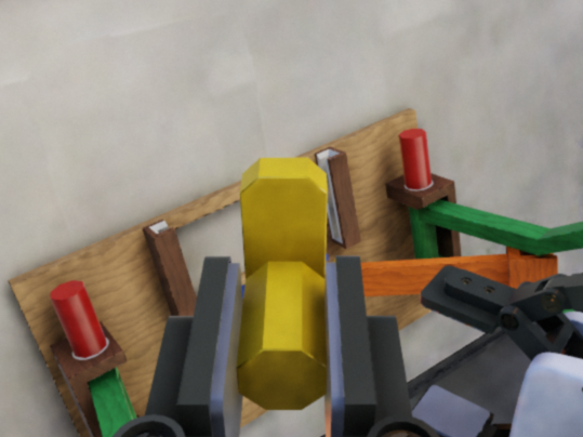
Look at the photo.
The pin at [73, 301] appears at a camera distance of 36.1 centimeters.
The camera depth at the yellow cross-shaped block at [291, 265] is 14.6 centimeters.
Measured from the camera, the point at [20, 24] is 34.3 centimeters away.
From where the picture was taken, the point at [148, 420] is about 10.7 centimeters away.
Out of the point at [433, 78] and the point at [156, 45], the one further from the camera is the point at [433, 78].
Seen from the camera, the point at [554, 60] lies further off than the point at [348, 227] by about 10.6 centimeters.
